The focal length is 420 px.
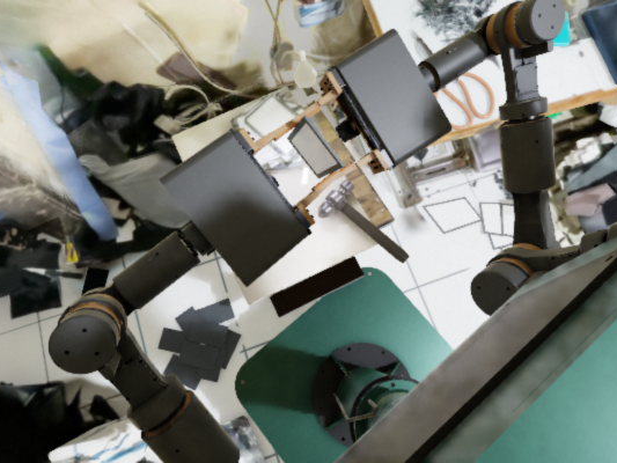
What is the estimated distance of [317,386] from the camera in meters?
1.049

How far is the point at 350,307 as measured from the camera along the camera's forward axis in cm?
111.0

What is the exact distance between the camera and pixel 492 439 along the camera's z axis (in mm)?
137

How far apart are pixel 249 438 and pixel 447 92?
3.493ft

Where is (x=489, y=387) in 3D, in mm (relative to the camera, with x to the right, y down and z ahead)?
(78, 67, 181)

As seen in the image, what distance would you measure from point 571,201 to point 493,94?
66.0 centimetres

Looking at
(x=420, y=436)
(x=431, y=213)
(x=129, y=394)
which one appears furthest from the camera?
(x=431, y=213)

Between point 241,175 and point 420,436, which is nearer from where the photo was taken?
point 420,436

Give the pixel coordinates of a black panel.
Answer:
(169, 339)

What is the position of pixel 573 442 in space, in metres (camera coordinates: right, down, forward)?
(0.083, 0.066, 0.132)

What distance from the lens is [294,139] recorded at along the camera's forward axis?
20.49 inches

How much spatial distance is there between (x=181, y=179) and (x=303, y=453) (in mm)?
847

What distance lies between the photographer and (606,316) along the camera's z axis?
0.154 meters

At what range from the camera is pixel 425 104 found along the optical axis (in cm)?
50.6

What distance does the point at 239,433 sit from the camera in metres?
1.217

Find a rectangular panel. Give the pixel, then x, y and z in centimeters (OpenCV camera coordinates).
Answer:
(327, 164), at (2.1, -7.7, 48.4)

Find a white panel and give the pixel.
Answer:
[446,211]

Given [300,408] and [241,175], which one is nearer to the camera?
[241,175]

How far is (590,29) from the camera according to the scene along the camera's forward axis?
75.9cm

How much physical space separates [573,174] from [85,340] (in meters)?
1.327
